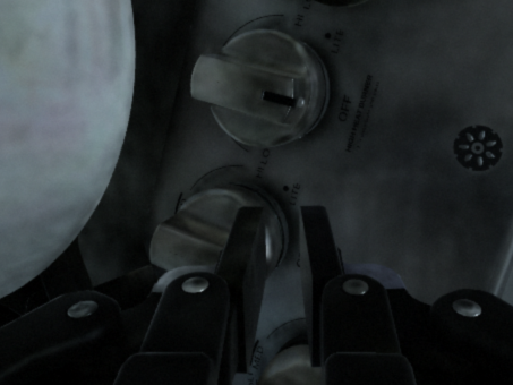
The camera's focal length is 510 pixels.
[request] Tell me the width of the stove knob at 245,84 in the real world. Answer in mm. Number only.
[reply] 42
